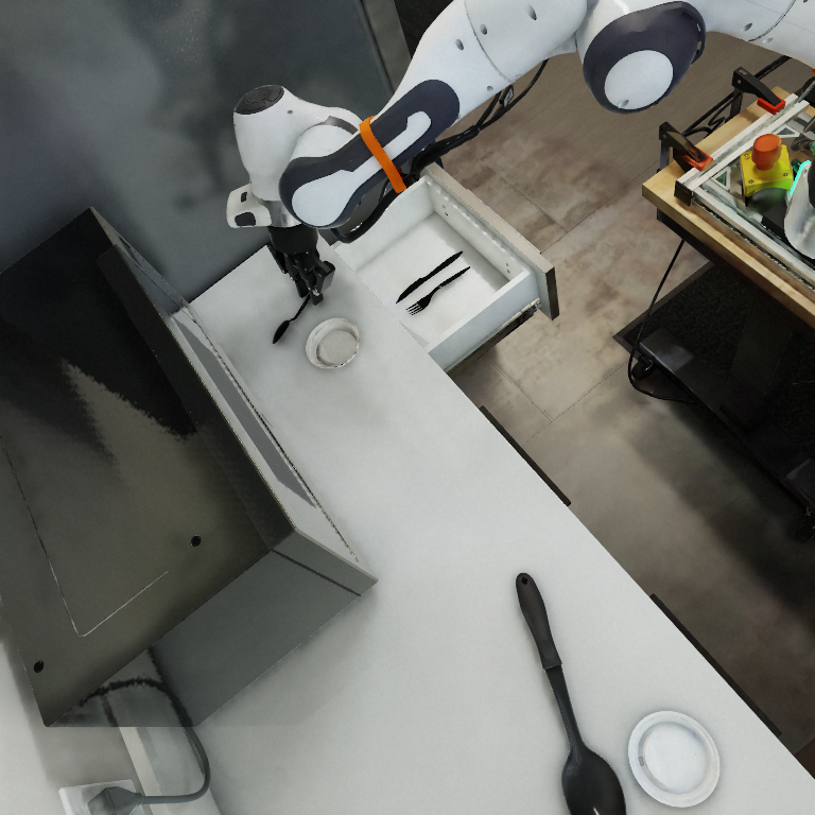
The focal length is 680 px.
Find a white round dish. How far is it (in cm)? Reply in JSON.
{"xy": [336, 346], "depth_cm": 111.5}
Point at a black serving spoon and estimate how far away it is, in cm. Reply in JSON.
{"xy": [582, 767], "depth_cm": 77.6}
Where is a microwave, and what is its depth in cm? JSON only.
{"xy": [174, 515], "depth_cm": 71.2}
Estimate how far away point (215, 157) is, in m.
1.087
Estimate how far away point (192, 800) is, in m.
0.808
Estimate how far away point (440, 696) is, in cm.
85.2
